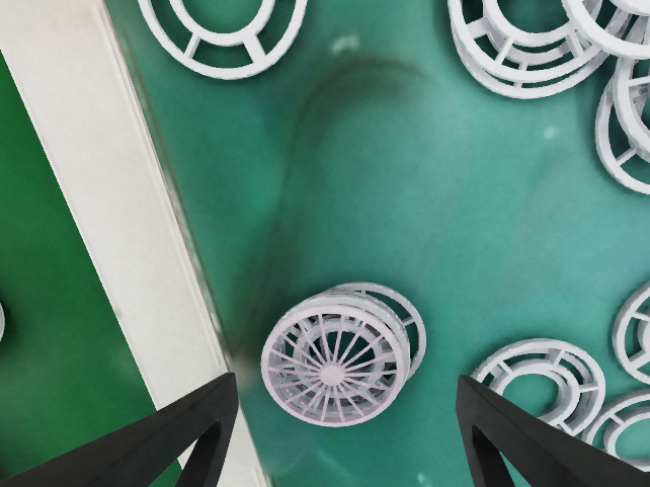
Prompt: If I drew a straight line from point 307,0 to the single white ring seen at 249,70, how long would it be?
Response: 2.8 cm

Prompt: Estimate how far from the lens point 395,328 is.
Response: 11.6 cm

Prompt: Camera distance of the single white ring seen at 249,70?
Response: 10.9 cm

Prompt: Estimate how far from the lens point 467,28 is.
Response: 9.6 cm

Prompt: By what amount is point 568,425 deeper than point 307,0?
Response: 3.0 cm

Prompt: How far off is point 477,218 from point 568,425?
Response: 10.0 cm

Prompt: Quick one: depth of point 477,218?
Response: 12.0 cm

